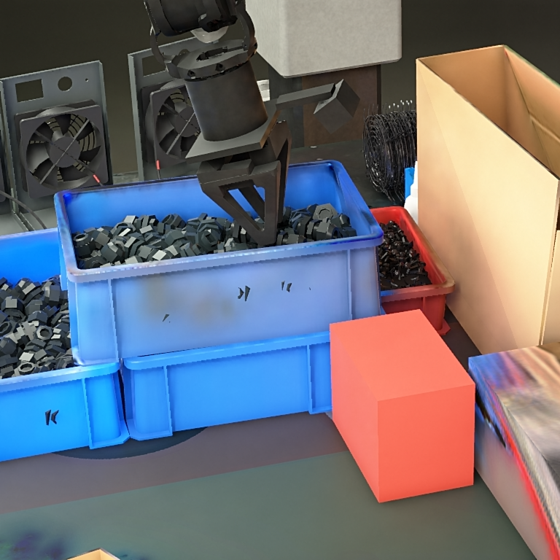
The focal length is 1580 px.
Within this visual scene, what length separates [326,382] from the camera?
54.27 inches

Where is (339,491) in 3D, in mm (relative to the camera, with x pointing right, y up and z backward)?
(48, -171, -1276)

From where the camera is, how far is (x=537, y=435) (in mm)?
1165

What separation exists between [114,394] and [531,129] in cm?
47.1

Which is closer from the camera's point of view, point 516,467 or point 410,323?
point 516,467

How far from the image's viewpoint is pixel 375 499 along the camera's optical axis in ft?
4.150

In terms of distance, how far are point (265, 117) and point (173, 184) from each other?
0.168 meters

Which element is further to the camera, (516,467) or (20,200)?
(20,200)

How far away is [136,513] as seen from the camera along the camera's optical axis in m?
1.261

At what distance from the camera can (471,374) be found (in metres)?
1.270

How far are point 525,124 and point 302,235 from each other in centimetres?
27.1

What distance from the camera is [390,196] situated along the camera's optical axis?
1786 mm

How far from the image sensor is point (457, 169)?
1430 millimetres

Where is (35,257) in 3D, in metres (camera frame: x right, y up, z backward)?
(-0.242, 0.022, -1.565)

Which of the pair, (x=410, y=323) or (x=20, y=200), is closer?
(x=410, y=323)

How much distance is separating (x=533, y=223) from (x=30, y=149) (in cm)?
66.1

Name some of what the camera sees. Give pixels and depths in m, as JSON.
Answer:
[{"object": "red box", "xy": [432, 415], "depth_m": 1.236}, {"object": "black wire cylinder", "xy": [386, 168], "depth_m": 1.752}]

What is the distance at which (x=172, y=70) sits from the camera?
1289 millimetres
